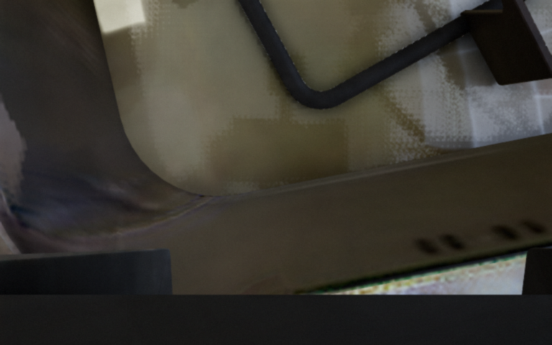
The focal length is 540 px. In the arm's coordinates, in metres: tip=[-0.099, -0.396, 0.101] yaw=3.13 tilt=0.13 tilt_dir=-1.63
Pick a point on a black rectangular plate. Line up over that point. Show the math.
Black rectangular plate: pixel (496, 35)
Where the gripper would land: (300, 171)
Error right in the picture ~ 0.097 m
Error up in the picture ~ 0.073 m
Picture right, in the arm's axes = (cos(yaw), sin(yaw)) = (cos(3.13), sin(3.13)) = (-1.000, 0.012)
Picture up, in the arm's axes = (-sin(yaw), cos(yaw)) = (-0.012, -1.000)
Move = error right * picture right + error up * picture up = 0.097 * (-1.000, 0.012) + 0.073 * (-0.012, -1.000) = (-0.098, -0.072) m
Target = tip + move = (-0.099, -0.396) + (-0.098, -0.072) = (-0.197, -0.468) m
Distance to move = sqrt((-0.098)**2 + (-0.072)**2) = 0.122 m
Lined up before moving (within 0.02 m)? 0.122 >= 0.02, so no
